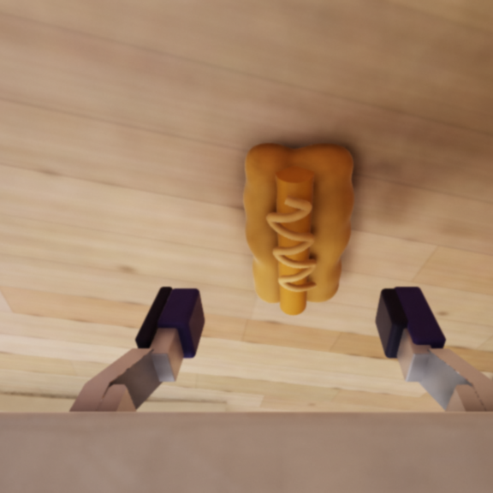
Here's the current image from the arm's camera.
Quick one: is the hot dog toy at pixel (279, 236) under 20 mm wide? no
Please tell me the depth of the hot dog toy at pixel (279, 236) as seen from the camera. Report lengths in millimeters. 156 mm
